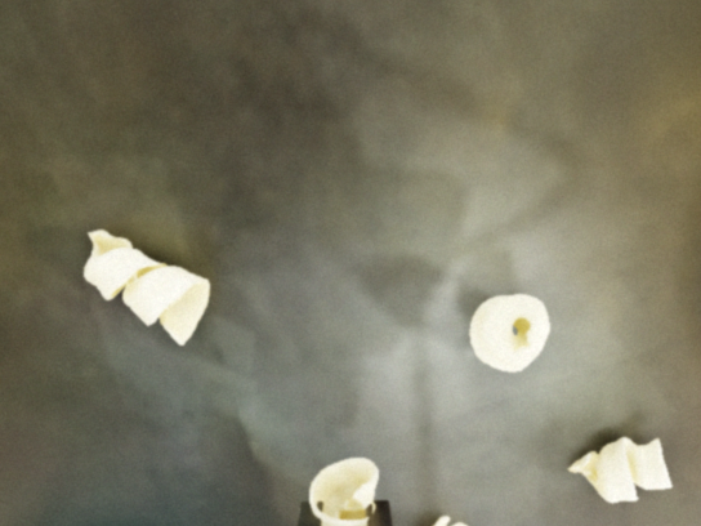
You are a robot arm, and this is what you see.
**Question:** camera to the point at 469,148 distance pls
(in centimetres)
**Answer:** 13.1

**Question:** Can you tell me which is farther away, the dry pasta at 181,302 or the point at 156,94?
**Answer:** dry pasta at 181,302

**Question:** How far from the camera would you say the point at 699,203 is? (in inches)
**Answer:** 5.3

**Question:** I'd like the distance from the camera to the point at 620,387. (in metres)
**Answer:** 0.158

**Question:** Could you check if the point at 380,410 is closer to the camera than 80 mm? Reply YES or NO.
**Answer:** NO

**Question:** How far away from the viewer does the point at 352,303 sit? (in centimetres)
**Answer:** 15.1

